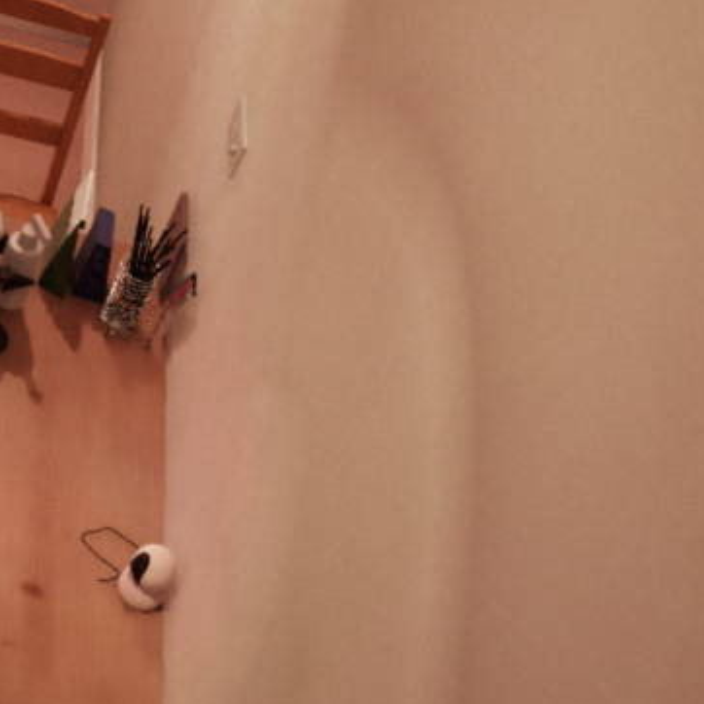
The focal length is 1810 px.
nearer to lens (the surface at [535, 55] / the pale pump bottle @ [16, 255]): the surface at [535, 55]
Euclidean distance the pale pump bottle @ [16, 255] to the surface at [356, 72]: 0.87 metres
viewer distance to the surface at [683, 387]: 1.55 metres
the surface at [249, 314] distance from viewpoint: 2.94 metres
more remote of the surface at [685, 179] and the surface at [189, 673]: the surface at [189, 673]
